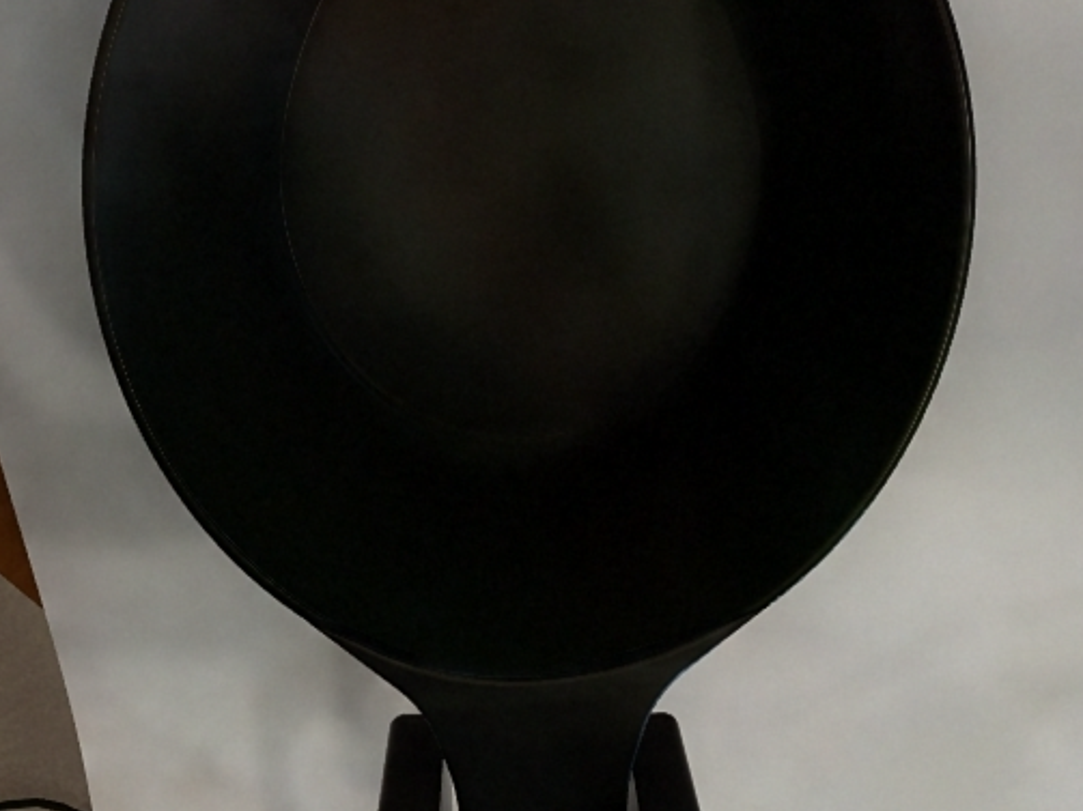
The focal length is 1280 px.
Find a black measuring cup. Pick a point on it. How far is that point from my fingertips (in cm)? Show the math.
Where the fingertips would meet: pixel (532, 778), depth ≈ 15.6 cm
Black measuring cup: pixel (625, 356), depth ≈ 15.7 cm
Forward = object depth - fingertip depth = 15.7 - 15.6 = 0.1 cm
Right of the fingertips ≈ 1.1 cm
Down from the fingertips ≈ -5.2 cm
Distance = √(forward² + right² + down²) = √(0.1² + 1.1² + (-5.2)²) = 5.3 cm
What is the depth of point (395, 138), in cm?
14.7
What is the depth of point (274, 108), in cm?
14.5
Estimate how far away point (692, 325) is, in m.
0.156
